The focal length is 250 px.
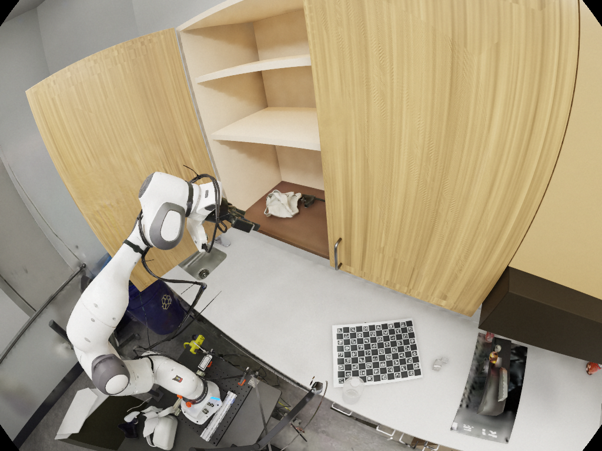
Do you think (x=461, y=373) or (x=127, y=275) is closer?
(x=127, y=275)

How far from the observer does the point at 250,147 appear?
3.045 feet

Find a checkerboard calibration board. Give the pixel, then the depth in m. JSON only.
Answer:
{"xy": [381, 350], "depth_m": 0.956}

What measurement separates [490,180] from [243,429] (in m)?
1.212

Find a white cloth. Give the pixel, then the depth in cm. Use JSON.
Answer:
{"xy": [285, 208], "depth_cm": 92.8}

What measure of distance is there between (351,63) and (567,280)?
0.630 metres

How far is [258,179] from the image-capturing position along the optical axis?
102.6cm

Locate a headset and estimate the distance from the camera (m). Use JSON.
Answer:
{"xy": [164, 437], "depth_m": 0.692}

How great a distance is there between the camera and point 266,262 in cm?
147.4

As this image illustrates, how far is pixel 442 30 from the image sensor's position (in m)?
0.240

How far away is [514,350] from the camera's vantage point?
0.777 m

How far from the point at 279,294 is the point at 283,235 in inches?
21.13

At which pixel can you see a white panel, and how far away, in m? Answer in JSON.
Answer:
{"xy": [84, 395], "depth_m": 0.876}

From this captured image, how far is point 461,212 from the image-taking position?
0.407m

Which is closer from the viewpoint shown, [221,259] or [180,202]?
[180,202]

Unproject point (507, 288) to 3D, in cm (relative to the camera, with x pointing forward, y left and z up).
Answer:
(36.6, -41.2, -12.6)

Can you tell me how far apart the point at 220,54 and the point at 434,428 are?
158.7 cm

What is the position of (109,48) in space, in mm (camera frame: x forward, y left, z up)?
(393, 503, 465)

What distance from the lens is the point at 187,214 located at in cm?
56.2

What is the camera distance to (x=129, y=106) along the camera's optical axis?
516 mm

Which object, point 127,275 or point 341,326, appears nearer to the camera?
point 127,275
